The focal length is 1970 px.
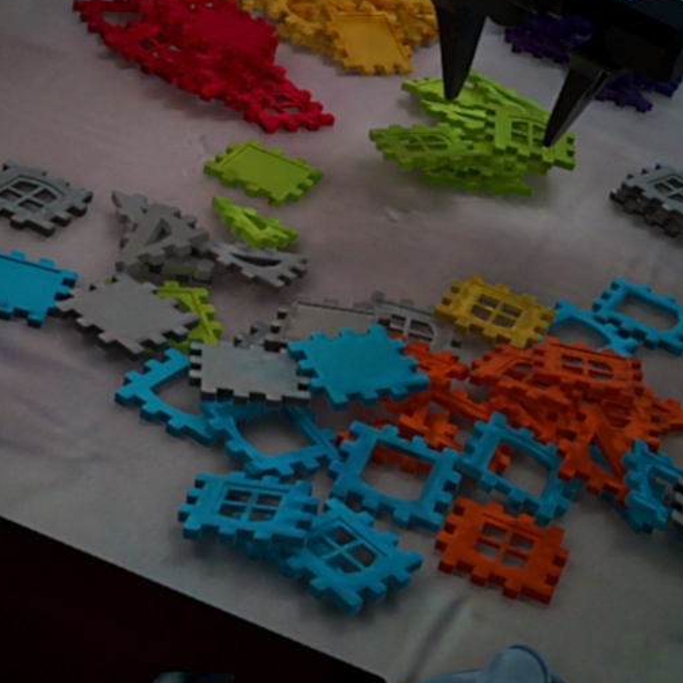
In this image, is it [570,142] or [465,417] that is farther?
[570,142]

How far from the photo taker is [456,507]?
85.8 centimetres

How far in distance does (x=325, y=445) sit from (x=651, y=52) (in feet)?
0.938

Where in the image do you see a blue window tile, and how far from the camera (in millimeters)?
[332, 520], 819 millimeters

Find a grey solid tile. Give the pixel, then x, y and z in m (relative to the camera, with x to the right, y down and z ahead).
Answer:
(226, 382), at (-0.051, 0.018, 0.876)

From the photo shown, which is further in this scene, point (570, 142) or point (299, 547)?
point (570, 142)

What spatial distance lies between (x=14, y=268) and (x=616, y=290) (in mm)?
327

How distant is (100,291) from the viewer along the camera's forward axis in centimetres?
92.5

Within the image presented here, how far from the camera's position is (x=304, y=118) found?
1.140 meters

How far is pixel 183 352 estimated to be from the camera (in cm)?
91.6

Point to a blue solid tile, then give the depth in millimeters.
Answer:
(31, 287), 927 millimeters

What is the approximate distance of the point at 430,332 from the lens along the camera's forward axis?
98.0 centimetres

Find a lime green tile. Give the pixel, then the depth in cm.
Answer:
[246, 165], 107.8 cm

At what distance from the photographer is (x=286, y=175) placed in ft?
3.540

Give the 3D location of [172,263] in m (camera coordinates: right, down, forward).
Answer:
(-0.082, -0.038, 0.956)

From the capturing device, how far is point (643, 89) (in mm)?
1300

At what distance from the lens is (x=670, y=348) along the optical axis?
1.019 meters

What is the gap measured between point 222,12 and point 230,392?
381mm

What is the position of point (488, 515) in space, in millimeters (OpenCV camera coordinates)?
(64, 76, 857)

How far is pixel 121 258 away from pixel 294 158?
0.180 m

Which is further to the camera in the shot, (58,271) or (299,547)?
(58,271)

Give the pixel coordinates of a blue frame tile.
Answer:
[518,440]
